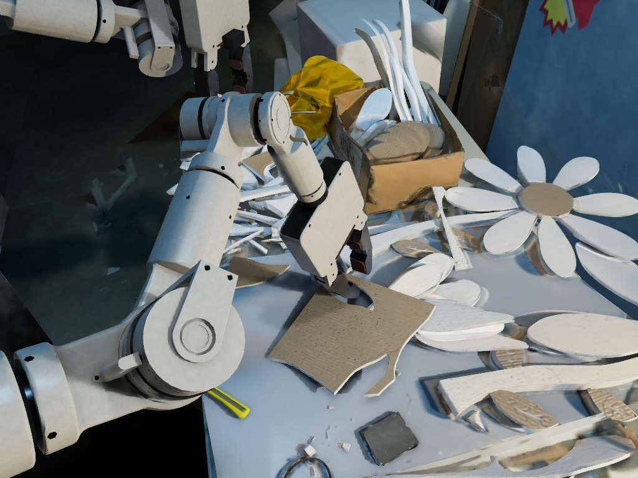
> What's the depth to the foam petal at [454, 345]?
Roughly 95cm from the viewpoint.
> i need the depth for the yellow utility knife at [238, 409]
Close to 89cm.
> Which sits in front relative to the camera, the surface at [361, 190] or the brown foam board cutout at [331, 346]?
It's the brown foam board cutout at [331, 346].
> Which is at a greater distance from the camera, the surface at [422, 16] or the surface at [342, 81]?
That would be the surface at [422, 16].
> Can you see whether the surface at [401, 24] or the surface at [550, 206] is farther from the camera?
It would be the surface at [401, 24].
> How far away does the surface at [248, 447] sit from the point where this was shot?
Depth: 85cm.
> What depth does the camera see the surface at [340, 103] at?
It's 136cm away.
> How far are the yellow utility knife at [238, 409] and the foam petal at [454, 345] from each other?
The distance is about 38cm.
